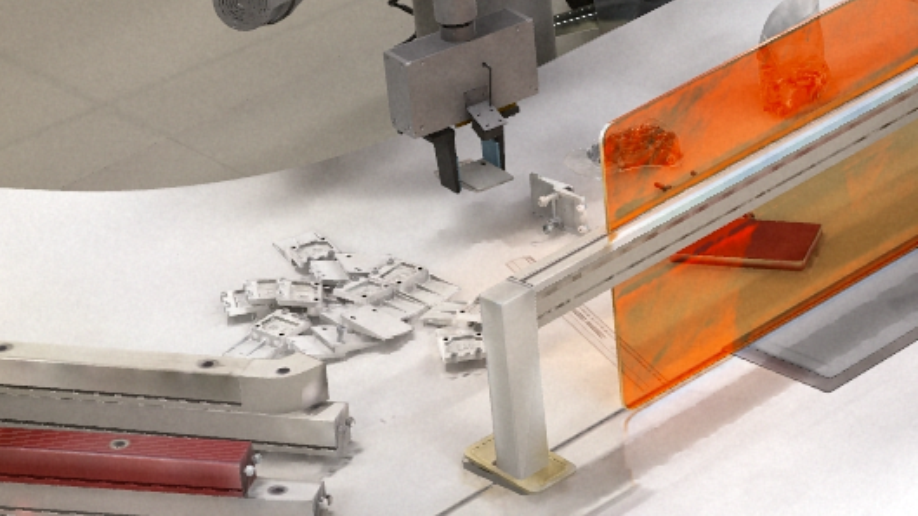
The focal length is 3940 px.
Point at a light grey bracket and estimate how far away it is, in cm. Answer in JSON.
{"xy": [320, 245], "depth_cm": 398.5}
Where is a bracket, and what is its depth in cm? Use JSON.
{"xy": [474, 181], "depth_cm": 397.2}
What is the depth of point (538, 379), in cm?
350.6
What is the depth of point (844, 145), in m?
3.718
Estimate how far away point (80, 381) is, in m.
3.674
